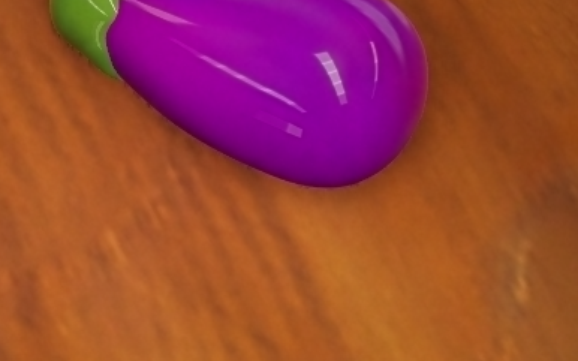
what's the real distance the purple eggplant at pixel (327, 83) to the point at (387, 238)
(in centimetres) Roughly is fine.
=> 3
Find out if the purple eggplant at pixel (327, 83) is farther than 60 cm from the camera
Reply YES or NO.
=> NO.
How far off is the point at (306, 75) from the point at (145, 327)? (in centimetres) Roughly is fine.
=> 5
